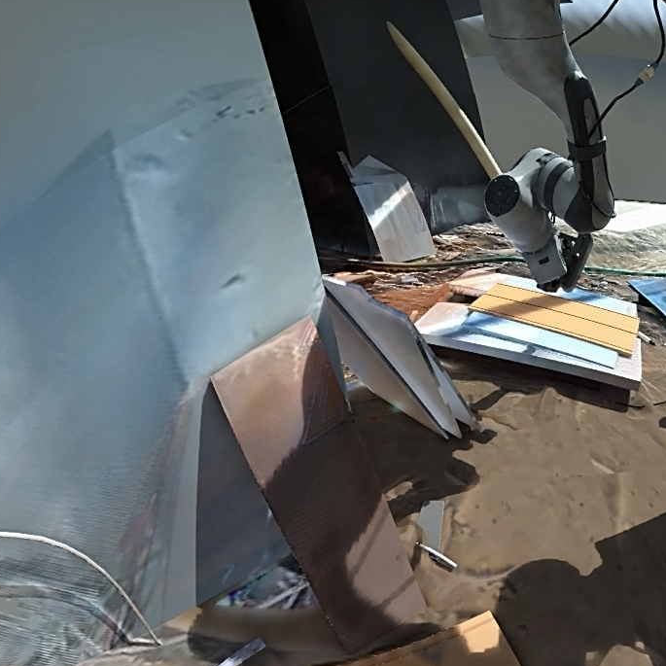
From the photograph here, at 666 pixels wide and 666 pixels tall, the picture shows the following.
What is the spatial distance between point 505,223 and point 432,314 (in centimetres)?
51.8

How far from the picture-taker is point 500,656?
294 millimetres

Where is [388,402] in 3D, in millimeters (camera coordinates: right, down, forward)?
(127, 155, 855)

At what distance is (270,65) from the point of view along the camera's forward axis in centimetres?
183.1

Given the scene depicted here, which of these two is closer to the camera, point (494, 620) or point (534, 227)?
point (494, 620)

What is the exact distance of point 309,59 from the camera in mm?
1575

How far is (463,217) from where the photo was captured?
215.5cm

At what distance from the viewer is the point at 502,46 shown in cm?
37.7

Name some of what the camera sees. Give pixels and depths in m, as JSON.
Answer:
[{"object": "pale rectangular slab", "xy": [624, 373], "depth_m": 0.656}, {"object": "pale rectangular panel", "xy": [407, 224], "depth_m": 1.720}, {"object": "orange wooden plank", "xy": [619, 337], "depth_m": 0.753}, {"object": "brown board", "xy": [299, 477], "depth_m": 0.391}, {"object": "light blue board", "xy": [536, 333], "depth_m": 0.843}]

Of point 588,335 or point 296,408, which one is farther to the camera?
point 588,335

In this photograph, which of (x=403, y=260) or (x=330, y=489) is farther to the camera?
(x=403, y=260)

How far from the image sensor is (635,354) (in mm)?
703

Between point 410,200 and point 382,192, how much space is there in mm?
142

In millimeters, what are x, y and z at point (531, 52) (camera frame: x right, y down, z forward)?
(258, -363, 355)

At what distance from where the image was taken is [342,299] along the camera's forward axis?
19.33 inches

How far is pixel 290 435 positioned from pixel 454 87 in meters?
2.395

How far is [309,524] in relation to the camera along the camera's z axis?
38.0cm

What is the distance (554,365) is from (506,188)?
0.429 m
